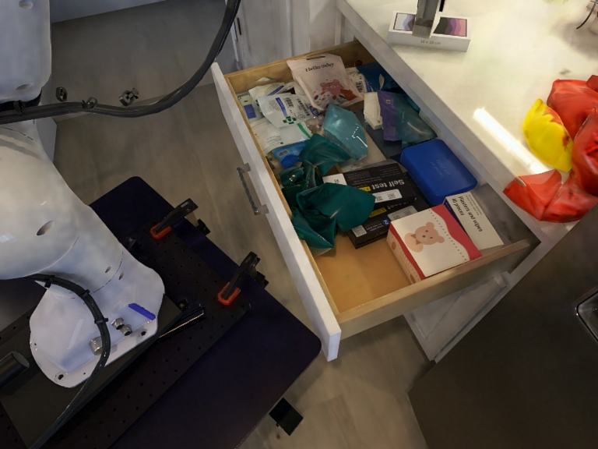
1. Compare point [12, 158] with the green purple packet at [398, 111]: which one is closer to the camera? Return JSON.
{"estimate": "point [12, 158]"}
2. Compare the dark green plastic packet at [318, 225] with point [152, 397]: which one is closer to the camera? Return JSON.
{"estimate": "point [152, 397]"}
3. Compare point [363, 72] with the white drawer at [346, 299]: which one is closer to the camera? Return JSON.
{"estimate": "white drawer at [346, 299]"}
4. Compare point [546, 291] with point [285, 160]: which one is closer to the camera? Return JSON.
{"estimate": "point [546, 291]"}
5. Compare point [293, 312] with point [346, 136]: which one is closer to the camera? Return JSON.
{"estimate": "point [346, 136]"}
6. Based on this photo, what's the distance between point [285, 160] and the green purple packet at [398, 111] (metres)? Roughly is fine. Return JSON.
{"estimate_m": 0.30}
